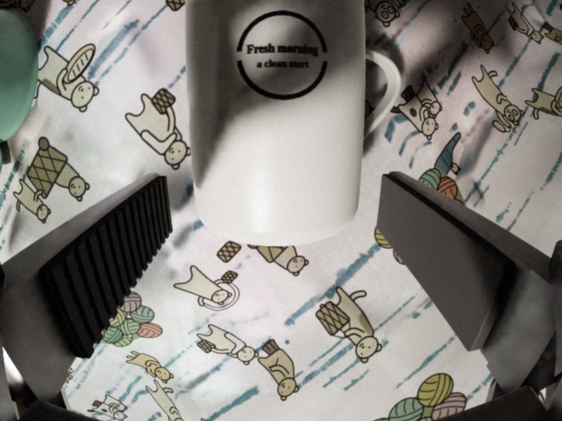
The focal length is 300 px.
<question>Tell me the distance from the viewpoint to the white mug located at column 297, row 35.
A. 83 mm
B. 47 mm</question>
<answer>A</answer>
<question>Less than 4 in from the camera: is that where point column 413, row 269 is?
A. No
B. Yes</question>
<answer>B</answer>
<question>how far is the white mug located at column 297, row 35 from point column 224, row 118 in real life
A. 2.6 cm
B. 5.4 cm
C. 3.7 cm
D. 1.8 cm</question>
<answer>C</answer>
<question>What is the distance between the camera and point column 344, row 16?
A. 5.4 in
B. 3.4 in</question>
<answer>B</answer>
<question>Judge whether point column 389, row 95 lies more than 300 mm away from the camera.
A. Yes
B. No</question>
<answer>B</answer>
